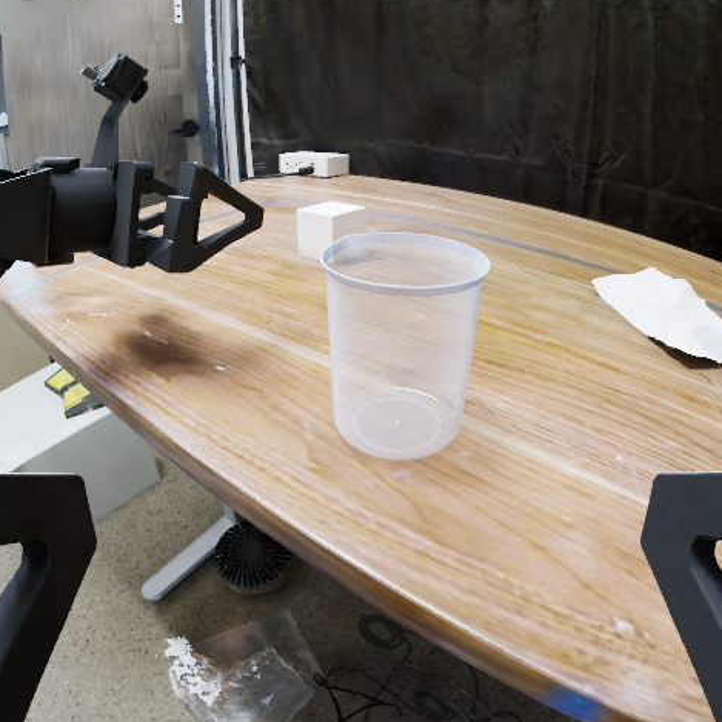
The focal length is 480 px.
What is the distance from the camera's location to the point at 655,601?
157 mm

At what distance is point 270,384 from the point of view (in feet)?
0.968

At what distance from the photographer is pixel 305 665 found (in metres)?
0.903

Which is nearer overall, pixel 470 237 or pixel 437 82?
pixel 470 237

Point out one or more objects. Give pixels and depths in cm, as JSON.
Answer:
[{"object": "white power outlet box", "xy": [307, 168], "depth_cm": 93.4}, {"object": "clear measuring cup", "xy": [417, 313], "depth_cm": 18.8}, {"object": "white tissue", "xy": [684, 320], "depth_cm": 35.8}]

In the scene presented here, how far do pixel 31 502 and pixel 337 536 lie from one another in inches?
6.05

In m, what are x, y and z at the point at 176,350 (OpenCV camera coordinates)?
(-0.135, -0.010, 0.334)

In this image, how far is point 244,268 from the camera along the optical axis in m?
0.477

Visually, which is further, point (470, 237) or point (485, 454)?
point (470, 237)

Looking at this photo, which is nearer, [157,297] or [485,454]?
[485,454]

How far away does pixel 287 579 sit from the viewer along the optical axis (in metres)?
1.106

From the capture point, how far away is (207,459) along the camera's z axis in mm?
235

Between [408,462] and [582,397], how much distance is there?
130 millimetres

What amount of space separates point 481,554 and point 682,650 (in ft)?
0.319

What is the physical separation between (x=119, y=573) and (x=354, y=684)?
0.689 metres

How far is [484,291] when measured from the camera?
1.395 feet

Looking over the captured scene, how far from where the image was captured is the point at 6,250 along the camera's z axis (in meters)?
0.212

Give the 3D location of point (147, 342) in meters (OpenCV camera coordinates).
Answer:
(-0.164, -0.017, 0.346)
